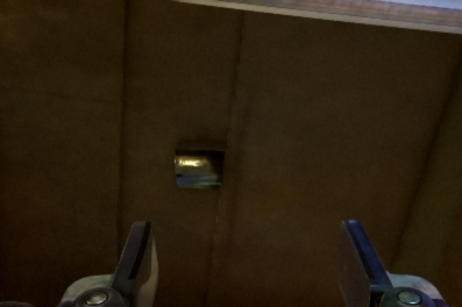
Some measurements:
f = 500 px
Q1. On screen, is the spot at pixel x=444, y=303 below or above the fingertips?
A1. In the picture, the spot at pixel x=444, y=303 is below the fingertips.

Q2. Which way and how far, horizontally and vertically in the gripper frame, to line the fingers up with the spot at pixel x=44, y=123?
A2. It's 16.8 cm left and 4.8 cm down.

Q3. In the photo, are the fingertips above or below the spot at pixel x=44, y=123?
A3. The fingertips appear below the spot at pixel x=44, y=123 in the photo.

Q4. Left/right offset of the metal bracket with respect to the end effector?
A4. Maybe 3.8 cm left.

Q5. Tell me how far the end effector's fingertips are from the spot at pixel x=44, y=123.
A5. I estimate 32.2 cm.

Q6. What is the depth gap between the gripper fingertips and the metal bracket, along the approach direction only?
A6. Roughly 25.6 cm.

